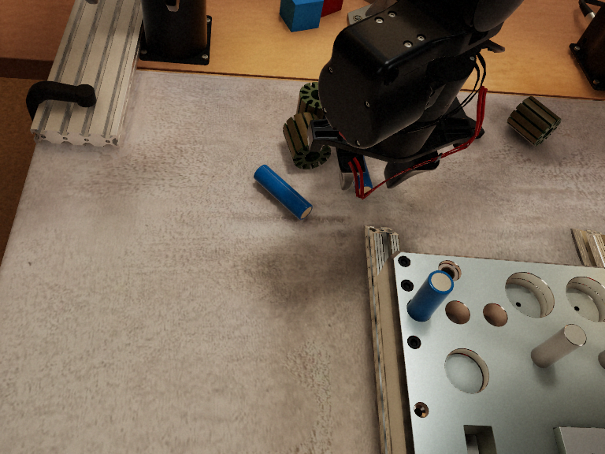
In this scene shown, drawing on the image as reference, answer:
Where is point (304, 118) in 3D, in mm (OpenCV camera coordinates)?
(2, -111, 535)

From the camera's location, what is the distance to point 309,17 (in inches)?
26.26

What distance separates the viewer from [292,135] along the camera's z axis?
0.524 meters

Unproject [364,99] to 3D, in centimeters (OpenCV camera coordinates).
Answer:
(3.8, -7.8, 32.2)

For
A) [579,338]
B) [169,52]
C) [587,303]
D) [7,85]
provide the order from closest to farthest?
[579,338]
[587,303]
[169,52]
[7,85]

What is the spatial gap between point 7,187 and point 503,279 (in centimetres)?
131.0

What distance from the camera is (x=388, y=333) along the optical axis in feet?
1.314

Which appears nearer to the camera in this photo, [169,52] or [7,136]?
[169,52]

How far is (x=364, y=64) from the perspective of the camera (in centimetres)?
30.7

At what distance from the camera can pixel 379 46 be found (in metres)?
0.308

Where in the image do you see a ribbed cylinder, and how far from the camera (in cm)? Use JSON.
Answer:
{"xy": [533, 113], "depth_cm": 58.9}

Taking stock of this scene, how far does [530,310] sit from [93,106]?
1.496ft

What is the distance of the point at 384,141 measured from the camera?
424 millimetres

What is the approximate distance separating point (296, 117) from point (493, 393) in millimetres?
313

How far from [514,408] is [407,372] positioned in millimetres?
77

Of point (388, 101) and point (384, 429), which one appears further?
point (384, 429)

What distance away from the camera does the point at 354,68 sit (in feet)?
1.029

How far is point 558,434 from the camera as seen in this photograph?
1.157 ft
